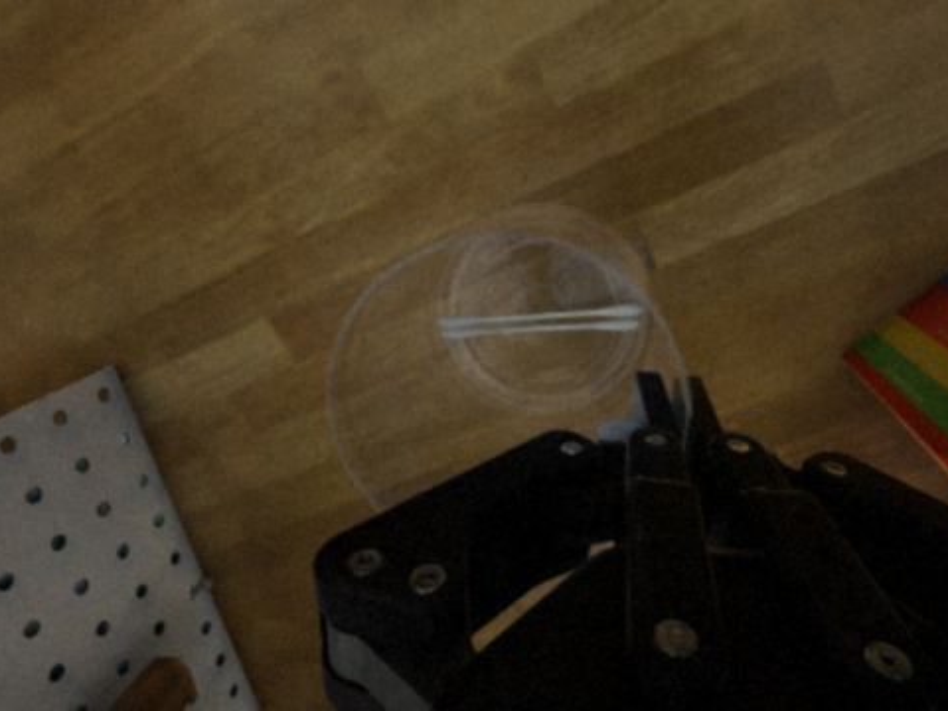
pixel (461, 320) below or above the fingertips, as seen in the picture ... above
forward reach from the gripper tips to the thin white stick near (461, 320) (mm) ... 61
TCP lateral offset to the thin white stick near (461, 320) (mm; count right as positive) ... -71
